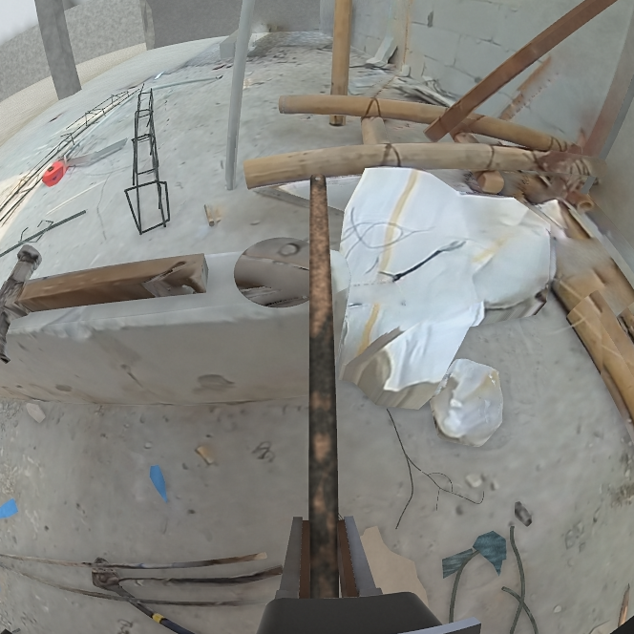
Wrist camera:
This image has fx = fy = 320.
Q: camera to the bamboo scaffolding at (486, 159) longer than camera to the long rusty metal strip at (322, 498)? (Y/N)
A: Y.
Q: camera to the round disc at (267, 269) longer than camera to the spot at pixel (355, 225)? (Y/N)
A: N.
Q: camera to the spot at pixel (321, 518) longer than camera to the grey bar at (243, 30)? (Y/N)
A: N.
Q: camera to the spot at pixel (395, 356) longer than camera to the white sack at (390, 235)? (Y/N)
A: N.
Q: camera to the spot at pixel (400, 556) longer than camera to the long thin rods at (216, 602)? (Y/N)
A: Y.
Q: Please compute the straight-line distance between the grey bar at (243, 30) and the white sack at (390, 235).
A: They're about 51.0 cm apart.
